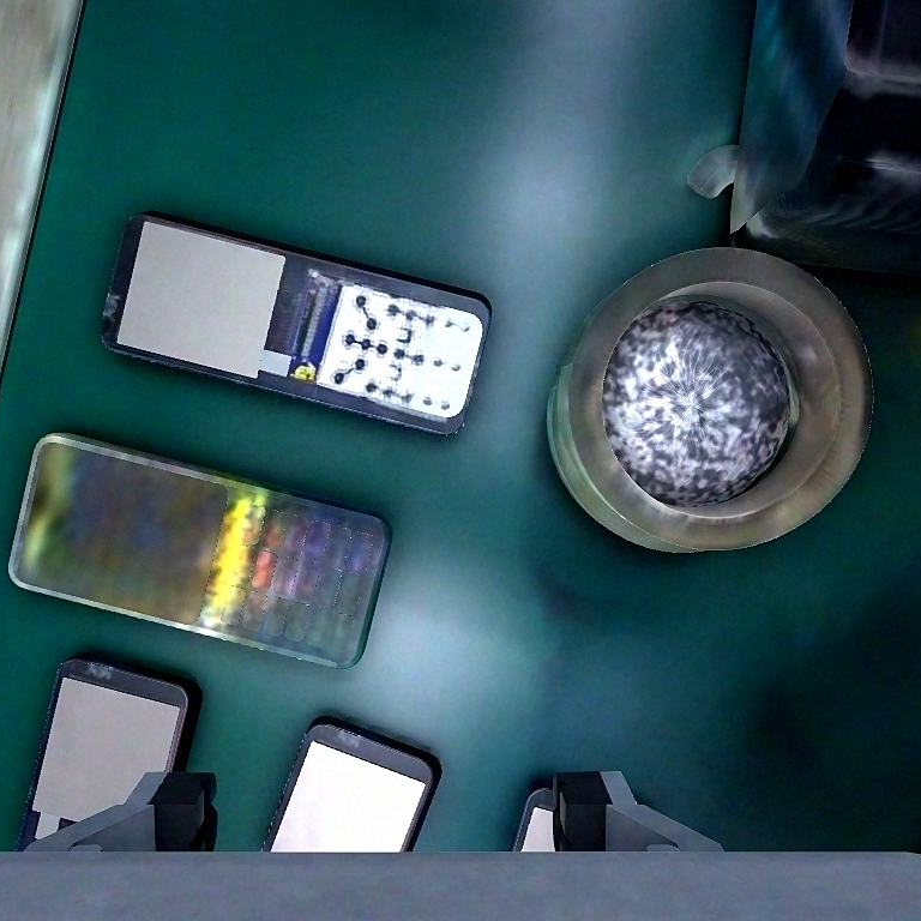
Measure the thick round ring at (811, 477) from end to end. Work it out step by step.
True size ≈ 9.1 cm
Endpoints: (608, 508), (827, 289)
Size in pixels = √((827 - 608)² + (508 - 289)²) = 310 px
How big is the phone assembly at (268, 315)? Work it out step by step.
True size ≈ 12.9 cm
Endpoints: (113, 276), (478, 368)
Size in pixels = √((478 - 113)² + (368 - 276)²) = 376 px
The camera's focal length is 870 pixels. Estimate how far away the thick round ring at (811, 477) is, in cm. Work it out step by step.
Distance = focal length × true size / size in pixels = 870 × 9.1 / 310 = 25.5 cm
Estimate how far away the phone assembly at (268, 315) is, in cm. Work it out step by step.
Distance = focal length × true size / size in pixels = 870 × 12.9 / 376 = 29.8 cm
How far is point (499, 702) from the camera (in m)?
0.315
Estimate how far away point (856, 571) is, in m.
0.309
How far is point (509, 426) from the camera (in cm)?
30.9
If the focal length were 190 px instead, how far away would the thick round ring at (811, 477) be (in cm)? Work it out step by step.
Distance = focal length × true size / size in pixels = 190 × 9.1 / 310 = 5.6 cm
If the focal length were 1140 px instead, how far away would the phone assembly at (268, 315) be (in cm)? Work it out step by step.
Distance = focal length × true size / size in pixels = 1140 × 12.9 / 376 = 39.1 cm
